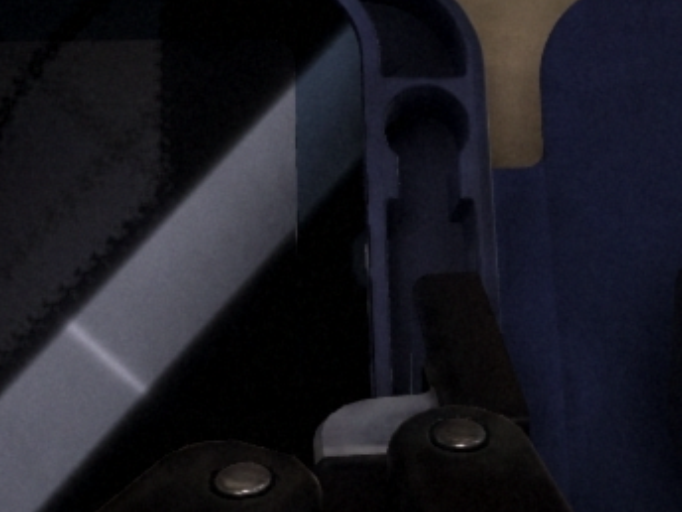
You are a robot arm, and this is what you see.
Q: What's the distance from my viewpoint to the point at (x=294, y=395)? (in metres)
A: 0.171 metres
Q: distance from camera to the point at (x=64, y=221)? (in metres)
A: 0.175 metres
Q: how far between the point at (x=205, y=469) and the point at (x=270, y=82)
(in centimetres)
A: 7.3 centimetres
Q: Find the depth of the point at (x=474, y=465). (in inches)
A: 4.7 inches
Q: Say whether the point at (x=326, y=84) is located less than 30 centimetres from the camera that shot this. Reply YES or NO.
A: YES
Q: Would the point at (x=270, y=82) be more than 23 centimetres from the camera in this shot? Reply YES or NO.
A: NO
